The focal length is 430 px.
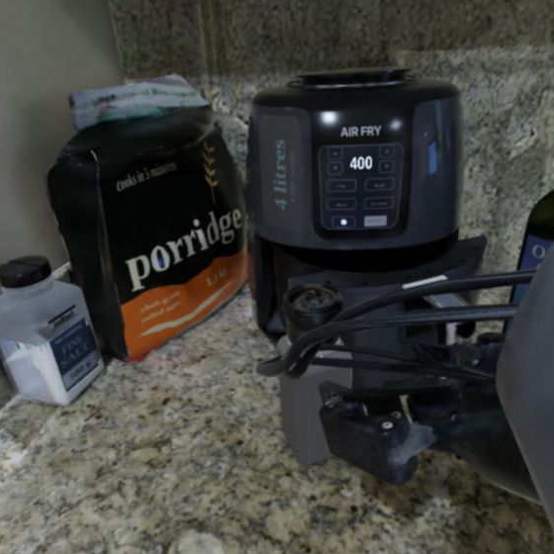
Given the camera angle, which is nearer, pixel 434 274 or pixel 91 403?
pixel 434 274

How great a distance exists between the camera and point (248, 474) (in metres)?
0.420

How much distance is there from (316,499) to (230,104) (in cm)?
58.7

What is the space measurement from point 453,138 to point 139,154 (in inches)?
14.19

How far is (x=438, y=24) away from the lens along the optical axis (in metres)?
0.588

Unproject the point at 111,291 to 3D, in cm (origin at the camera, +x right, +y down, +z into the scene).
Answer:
(-21.1, 1.8, 54.9)

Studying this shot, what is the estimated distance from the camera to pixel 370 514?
0.378m

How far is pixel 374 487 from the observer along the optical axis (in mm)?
401

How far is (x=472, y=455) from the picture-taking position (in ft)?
0.663

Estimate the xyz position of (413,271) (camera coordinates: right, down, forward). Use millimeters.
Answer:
(136, -6, 433)

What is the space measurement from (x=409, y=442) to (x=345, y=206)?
0.280 metres

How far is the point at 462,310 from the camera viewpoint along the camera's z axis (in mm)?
122

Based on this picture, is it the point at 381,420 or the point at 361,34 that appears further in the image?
the point at 361,34

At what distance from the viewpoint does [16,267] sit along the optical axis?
0.472m

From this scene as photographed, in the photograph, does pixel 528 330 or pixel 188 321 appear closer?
pixel 528 330

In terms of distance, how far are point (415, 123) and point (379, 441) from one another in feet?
1.080

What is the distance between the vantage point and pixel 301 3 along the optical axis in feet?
2.019
